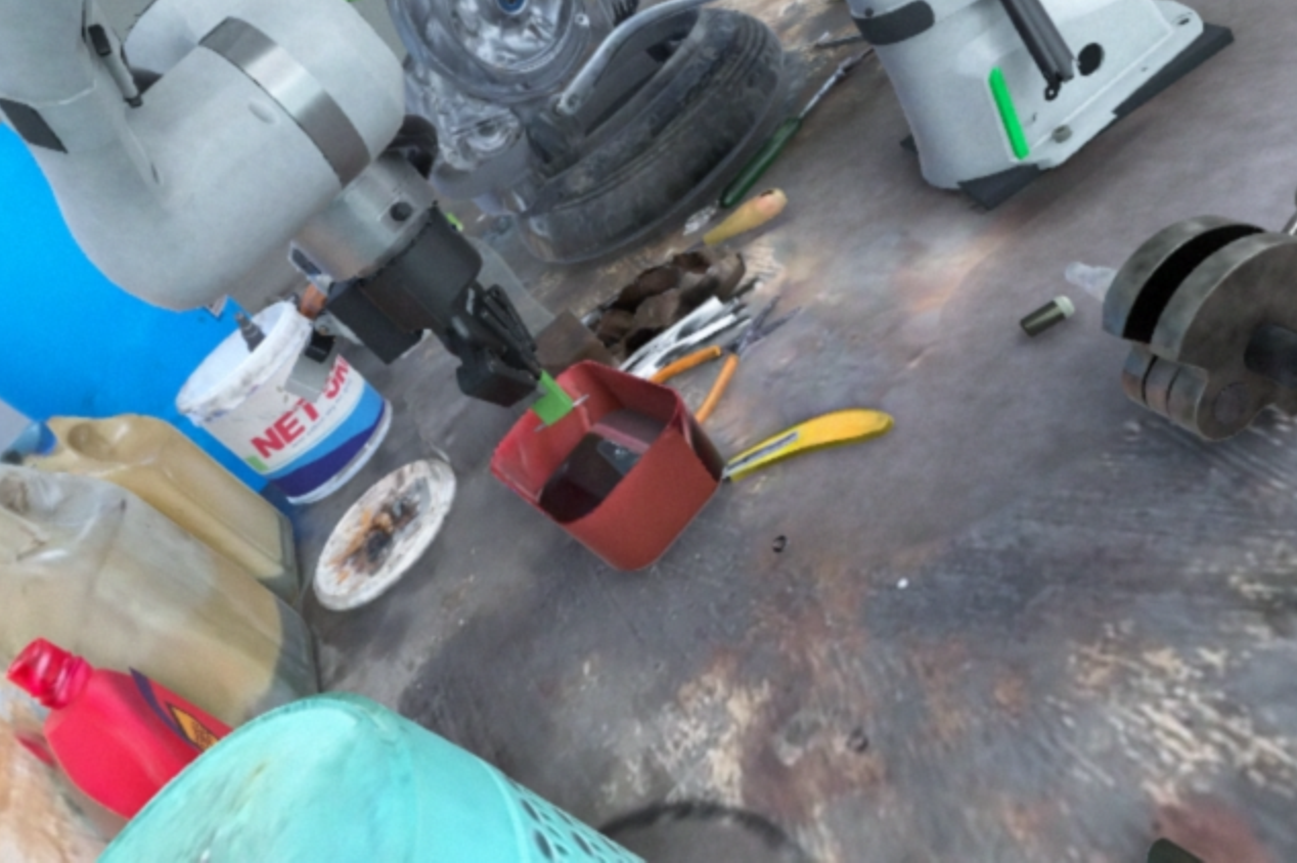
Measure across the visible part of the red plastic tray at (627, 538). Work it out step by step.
True size ≈ 12.9 cm
Edges: (560, 527), (671, 388)
Apparent size = √((671 - 560)² + (527 - 388)²) = 178 px
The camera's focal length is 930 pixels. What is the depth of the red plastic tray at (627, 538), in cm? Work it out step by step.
Depth = focal length × true size / apparent size = 930 × 12.9 / 178 = 67.4 cm
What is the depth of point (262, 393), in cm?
108.4
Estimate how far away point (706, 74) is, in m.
1.047
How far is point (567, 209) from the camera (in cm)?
109.0
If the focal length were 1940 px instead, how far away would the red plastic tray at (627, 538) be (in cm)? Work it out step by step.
Depth = focal length × true size / apparent size = 1940 × 12.9 / 178 = 140.6 cm
